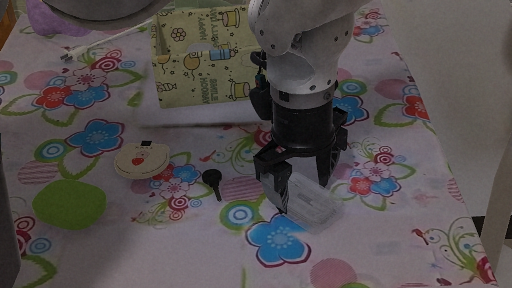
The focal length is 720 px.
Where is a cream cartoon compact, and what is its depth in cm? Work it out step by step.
Position in the image: (156, 161)
Endpoints: (114, 160), (169, 160)
Size in the image = 169 - 114 = 55 px
Actual size: about 7.9 cm
Distance = focal length * actual size / size in the image = 720 * 7.9 / 55 = 103.4 cm
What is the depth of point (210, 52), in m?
1.096
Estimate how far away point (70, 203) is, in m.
0.934
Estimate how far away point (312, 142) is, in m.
0.839
